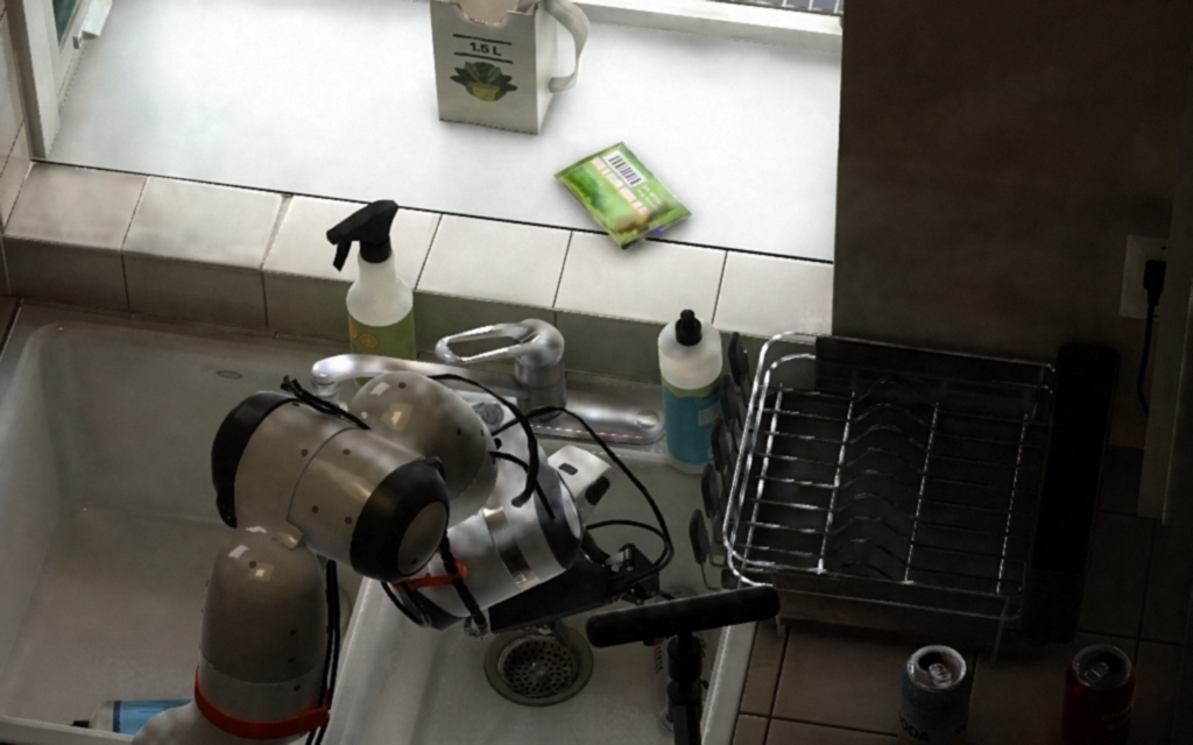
### In this image, is the dish rack cutlery holder near 1086,377 narrower than 3 centimeters? Yes or no?
No.

### Could you estimate how far the spray bottle near 382,311 is from the camera?
435 centimeters.

